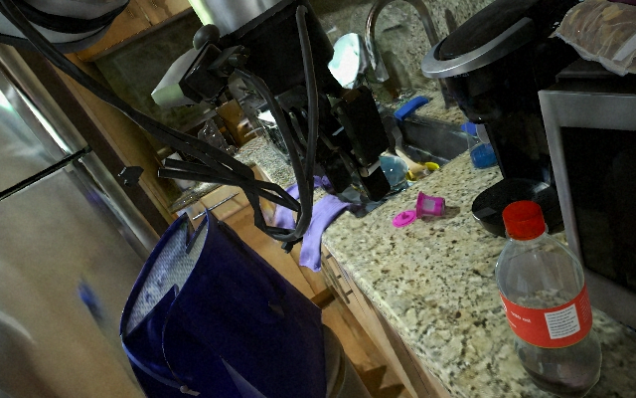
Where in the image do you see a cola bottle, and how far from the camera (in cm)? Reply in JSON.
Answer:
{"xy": [550, 349], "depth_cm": 36.3}

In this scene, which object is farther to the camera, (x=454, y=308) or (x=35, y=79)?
(x=35, y=79)

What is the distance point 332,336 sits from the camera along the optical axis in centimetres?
89.7

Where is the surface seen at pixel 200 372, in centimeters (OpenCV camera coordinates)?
(-19.8, 29.2, 67.7)

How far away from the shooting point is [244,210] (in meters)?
1.67

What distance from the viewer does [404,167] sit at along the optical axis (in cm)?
119.4

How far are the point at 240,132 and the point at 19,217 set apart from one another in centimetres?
85.9

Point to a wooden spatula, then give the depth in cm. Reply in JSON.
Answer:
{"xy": [417, 168], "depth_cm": 104.4}

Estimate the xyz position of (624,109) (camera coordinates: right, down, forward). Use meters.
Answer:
(0.217, -0.063, 0.284)

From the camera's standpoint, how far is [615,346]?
0.43 meters

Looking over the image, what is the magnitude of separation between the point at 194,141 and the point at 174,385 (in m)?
0.40

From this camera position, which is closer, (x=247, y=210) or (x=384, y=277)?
(x=384, y=277)

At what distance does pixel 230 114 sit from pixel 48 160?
0.71 m

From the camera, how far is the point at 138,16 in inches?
60.21

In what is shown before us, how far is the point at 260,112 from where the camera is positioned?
139.6 cm

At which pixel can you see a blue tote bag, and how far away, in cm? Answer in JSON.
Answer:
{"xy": [221, 344], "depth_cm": 58.6}

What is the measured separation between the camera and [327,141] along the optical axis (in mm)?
331

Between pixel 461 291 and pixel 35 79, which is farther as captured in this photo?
pixel 35 79

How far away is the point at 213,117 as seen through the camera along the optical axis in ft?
5.53

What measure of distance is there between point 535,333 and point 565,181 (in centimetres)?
14.2
